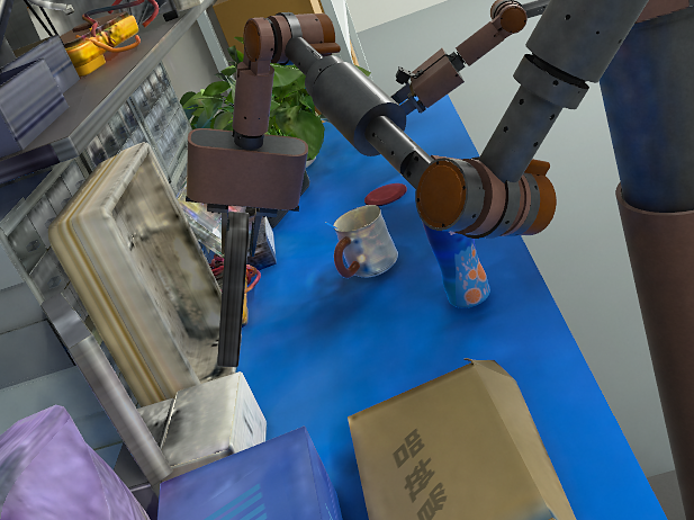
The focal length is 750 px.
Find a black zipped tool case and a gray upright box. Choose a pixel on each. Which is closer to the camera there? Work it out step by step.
Black zipped tool case: pixel (233, 290), depth: about 100.0 cm
Gray upright box: pixel (57, 313), depth: about 81.3 cm
Comparison: 81.3 < 100.0
Answer: gray upright box
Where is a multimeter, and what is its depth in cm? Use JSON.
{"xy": [90, 59], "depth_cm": 107.8}
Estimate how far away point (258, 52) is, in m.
0.840
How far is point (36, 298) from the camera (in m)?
0.845
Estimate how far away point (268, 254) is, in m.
1.371
